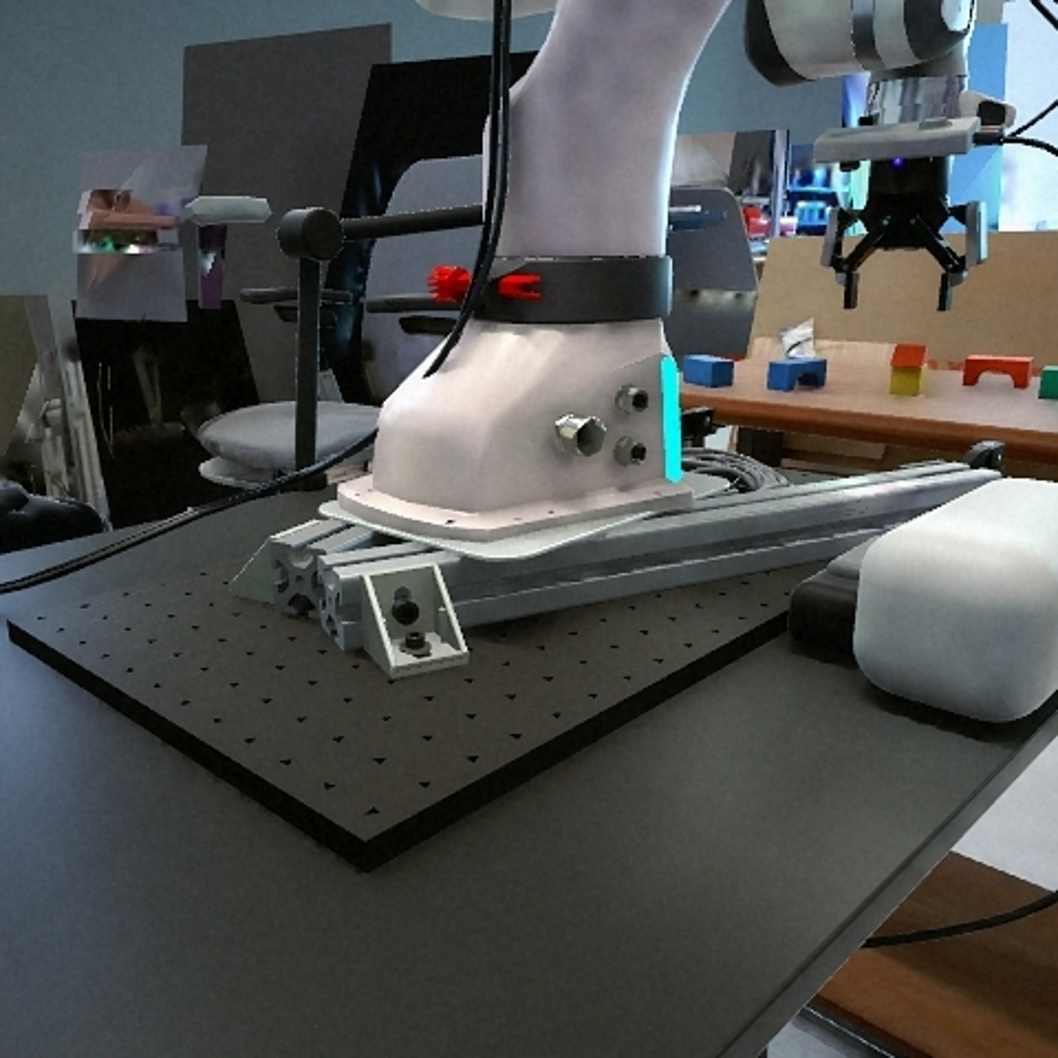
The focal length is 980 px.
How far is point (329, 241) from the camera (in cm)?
84.4
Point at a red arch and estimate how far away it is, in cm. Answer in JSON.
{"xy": [1017, 373], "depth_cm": 101.8}
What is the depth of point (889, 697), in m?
0.451
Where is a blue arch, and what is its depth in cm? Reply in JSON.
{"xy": [785, 378], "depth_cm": 104.2}
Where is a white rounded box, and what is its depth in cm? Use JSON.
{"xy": [1010, 587], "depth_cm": 39.3}
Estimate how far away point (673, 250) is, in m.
2.805
